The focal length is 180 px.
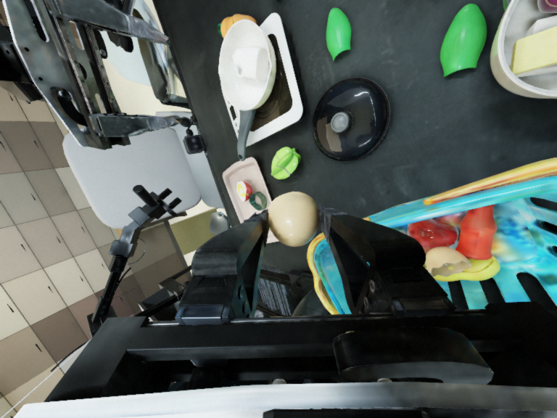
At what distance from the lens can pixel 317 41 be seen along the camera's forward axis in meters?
0.268

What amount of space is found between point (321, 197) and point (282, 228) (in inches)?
9.63

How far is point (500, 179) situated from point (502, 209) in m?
0.143

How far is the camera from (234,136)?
0.440 meters

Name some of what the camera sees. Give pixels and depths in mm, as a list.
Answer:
- black round lid (366, 115): 249 mm
- green toy food (286, 153): 328 mm
- white pan (232, 88): 334 mm
- light brown toy food (290, 229): 122 mm

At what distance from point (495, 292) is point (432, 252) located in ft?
0.365

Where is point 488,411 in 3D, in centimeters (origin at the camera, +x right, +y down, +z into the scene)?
(3.8, 3.6, 3.2)

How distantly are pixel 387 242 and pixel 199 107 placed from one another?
1.869 ft

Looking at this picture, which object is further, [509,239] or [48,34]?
[509,239]

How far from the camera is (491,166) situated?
20.6cm

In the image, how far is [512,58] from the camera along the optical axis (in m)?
0.157

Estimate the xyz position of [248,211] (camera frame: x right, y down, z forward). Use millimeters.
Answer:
(-86, 7, 504)

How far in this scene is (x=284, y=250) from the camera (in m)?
0.470

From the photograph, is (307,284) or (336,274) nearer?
(336,274)

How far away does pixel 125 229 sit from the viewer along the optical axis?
1.625 ft

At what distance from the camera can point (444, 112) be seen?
214 mm

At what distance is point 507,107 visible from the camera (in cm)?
18.6

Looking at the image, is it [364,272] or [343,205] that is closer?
[364,272]
